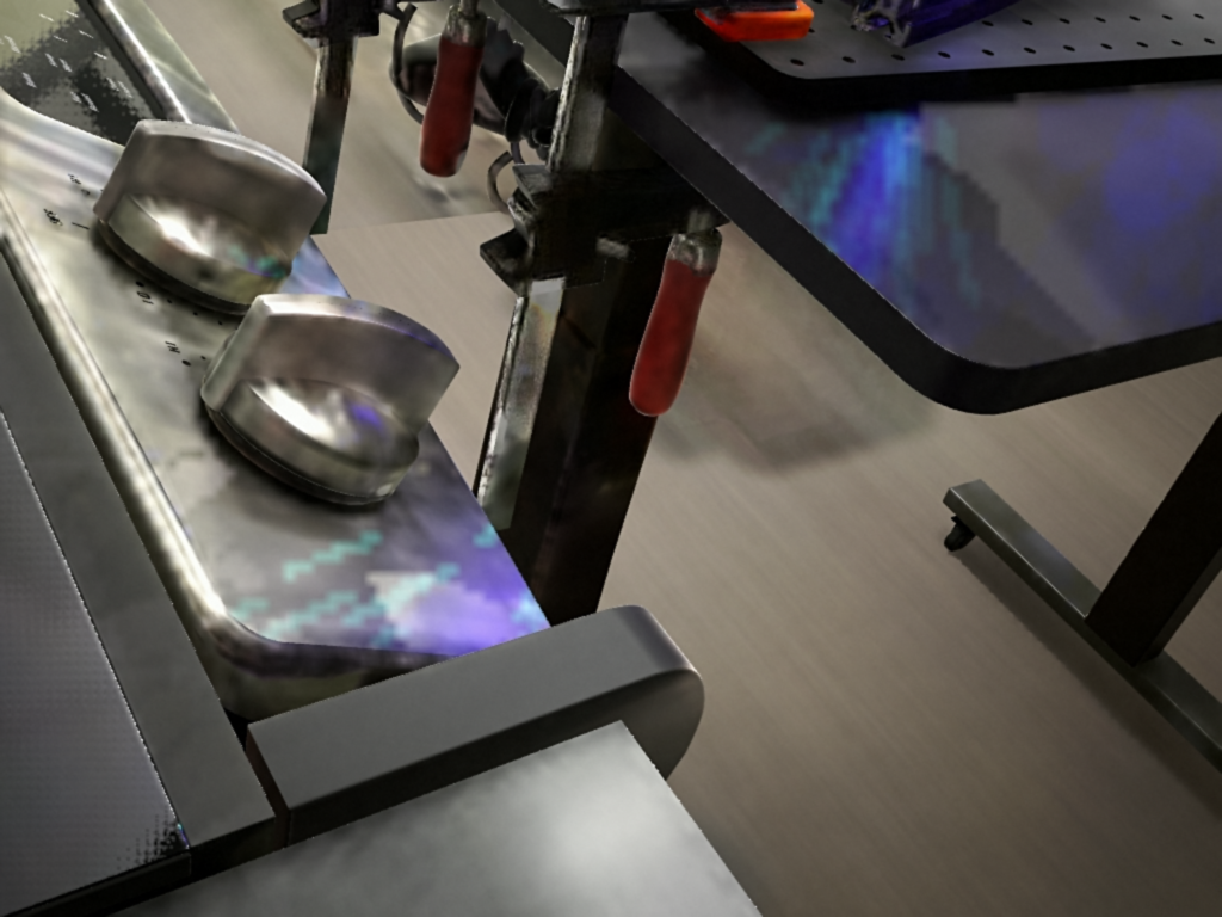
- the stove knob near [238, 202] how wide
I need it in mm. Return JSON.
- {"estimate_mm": 53}
